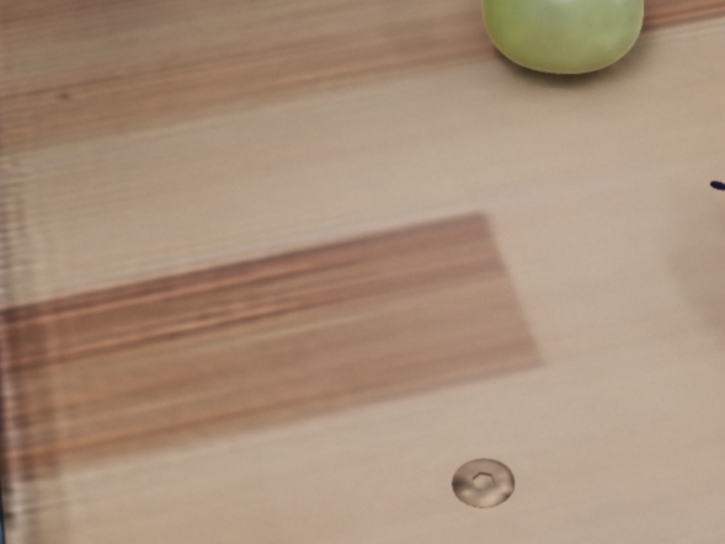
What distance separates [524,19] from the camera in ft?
0.784

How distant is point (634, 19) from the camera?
0.241 m

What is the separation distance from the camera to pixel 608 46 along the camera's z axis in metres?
0.241

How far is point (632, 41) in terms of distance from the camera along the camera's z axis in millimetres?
244
